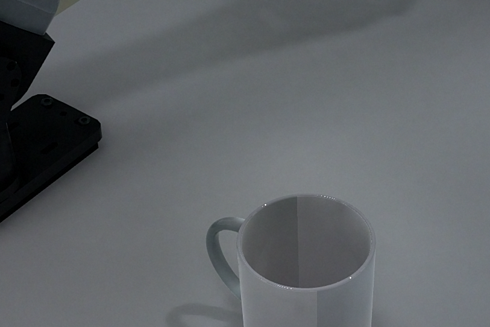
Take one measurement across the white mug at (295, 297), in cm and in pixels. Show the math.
Actual span ~ 8.6 cm
Opposite edges: (243, 316), (374, 269)
Apparent span = sqrt((374 - 243)**2 + (316 - 269)**2) = 139 px
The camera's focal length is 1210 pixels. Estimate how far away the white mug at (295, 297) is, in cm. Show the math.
Distance from the camera = focal length * actual span / apparent span = 1210 * 8.6 / 139 = 74.9 cm
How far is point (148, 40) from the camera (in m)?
1.014
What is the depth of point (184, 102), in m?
0.954
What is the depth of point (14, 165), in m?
0.856
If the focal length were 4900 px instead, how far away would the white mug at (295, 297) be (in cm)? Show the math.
Distance from the camera = focal length * actual span / apparent span = 4900 * 8.6 / 139 = 303.2 cm
